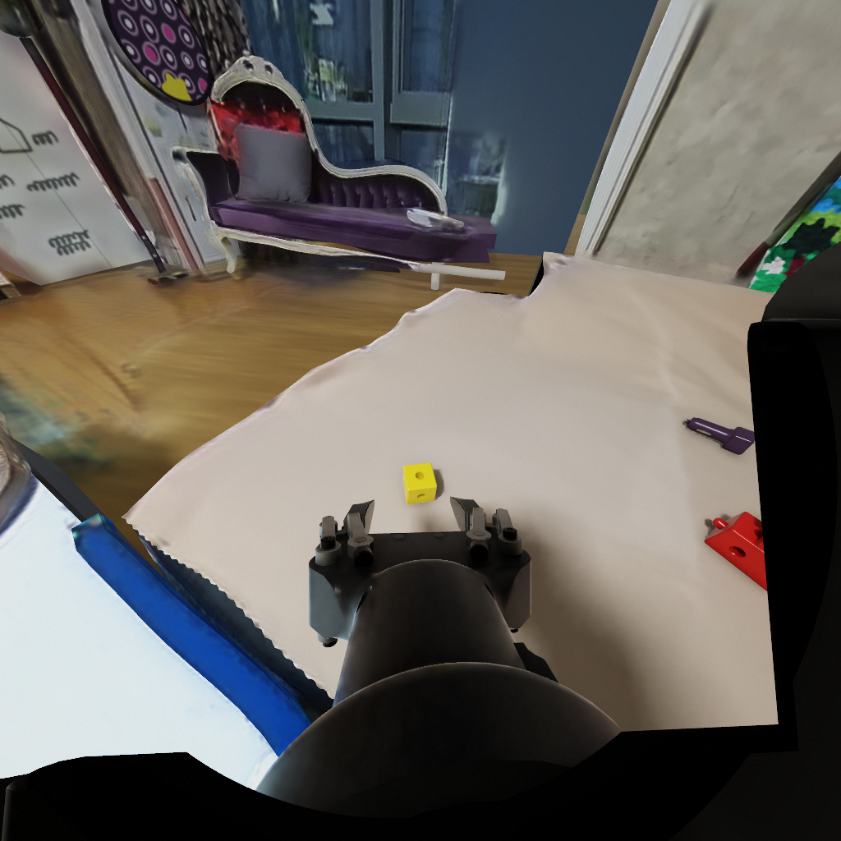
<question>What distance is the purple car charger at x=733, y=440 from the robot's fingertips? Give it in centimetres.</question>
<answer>The gap from the gripper tips to the purple car charger at x=733, y=440 is around 42.3 centimetres.</answer>
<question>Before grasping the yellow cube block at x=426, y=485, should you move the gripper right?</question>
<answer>yes</answer>
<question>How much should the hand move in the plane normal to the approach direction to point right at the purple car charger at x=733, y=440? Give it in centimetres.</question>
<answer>The sideways and vertical offset from the gripper's axis to the purple car charger at x=733, y=440 is 41.2 centimetres to the right and 4.2 centimetres up.</answer>
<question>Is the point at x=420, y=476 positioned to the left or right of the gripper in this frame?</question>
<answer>The side of the gripper that the point at x=420, y=476 is on is the right.</answer>
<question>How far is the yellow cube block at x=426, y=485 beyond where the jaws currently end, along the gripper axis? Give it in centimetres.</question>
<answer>The approach-axis offset between the TCP and the yellow cube block at x=426, y=485 is 7.7 centimetres.</answer>
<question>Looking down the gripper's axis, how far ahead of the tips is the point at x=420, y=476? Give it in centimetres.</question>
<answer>The approach-axis offset between the TCP and the point at x=420, y=476 is 9.6 centimetres.</answer>
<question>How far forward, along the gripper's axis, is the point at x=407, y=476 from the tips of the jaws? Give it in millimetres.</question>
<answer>Along where the gripper points, the separation between its tips and the point at x=407, y=476 is 85 millimetres.</answer>
